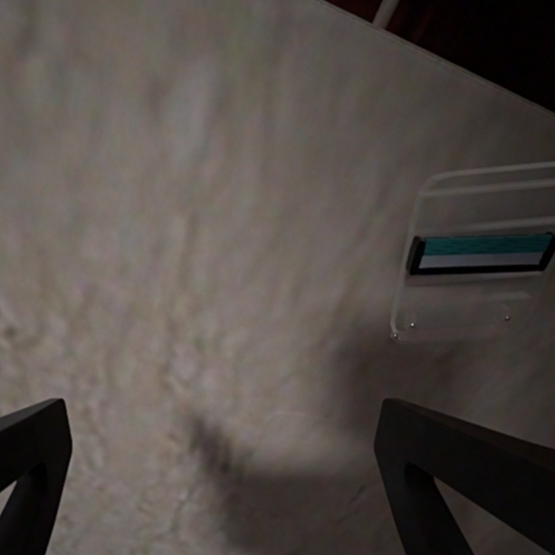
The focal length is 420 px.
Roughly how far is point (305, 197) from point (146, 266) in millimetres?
52

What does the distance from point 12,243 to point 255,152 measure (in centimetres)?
7.7

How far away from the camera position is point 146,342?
0.14 m

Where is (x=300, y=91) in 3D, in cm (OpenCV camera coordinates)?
(0.4, -4.4, 11.6)

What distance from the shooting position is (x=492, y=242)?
5.29 inches

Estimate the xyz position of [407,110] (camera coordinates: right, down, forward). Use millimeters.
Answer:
(31, -40, 122)

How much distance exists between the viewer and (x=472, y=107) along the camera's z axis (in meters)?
0.12

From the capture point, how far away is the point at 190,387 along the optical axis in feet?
0.52

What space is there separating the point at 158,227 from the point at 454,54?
592 mm

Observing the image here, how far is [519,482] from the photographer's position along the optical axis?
55 millimetres

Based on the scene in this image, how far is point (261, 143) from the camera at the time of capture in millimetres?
120

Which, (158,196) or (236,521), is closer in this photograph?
(158,196)

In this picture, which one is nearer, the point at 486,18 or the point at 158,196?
the point at 158,196

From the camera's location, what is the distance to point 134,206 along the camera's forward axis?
12.2 cm

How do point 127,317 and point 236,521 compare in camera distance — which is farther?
point 236,521

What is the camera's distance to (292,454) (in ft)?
0.60

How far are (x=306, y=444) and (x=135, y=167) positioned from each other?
13.3 cm
